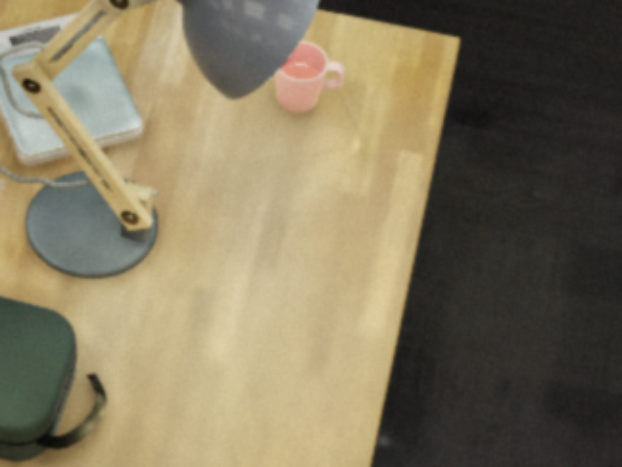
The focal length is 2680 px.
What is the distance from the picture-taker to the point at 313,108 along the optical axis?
3.160 metres

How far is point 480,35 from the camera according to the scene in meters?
4.227

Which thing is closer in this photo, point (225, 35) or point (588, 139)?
point (225, 35)

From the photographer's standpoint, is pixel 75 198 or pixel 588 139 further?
pixel 588 139

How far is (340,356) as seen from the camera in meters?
2.946

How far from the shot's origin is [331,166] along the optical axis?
10.199 ft

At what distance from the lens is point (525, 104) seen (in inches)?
163.28

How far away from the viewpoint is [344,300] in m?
2.993

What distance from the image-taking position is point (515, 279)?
155.08 inches

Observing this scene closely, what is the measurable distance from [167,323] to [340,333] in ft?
0.627

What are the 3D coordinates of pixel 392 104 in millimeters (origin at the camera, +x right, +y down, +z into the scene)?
(97, -152, 3174)

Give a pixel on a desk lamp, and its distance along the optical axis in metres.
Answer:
(237,18), 2.603 metres

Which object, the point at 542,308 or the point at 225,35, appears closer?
the point at 225,35

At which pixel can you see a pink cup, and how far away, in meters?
(296, 73), 3.144 meters

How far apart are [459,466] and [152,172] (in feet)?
2.804

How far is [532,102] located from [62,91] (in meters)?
1.219

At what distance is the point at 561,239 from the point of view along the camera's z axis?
3992 millimetres

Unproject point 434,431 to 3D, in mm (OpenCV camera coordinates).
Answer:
(173, 277, 3764)

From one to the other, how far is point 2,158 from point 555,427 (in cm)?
106.0
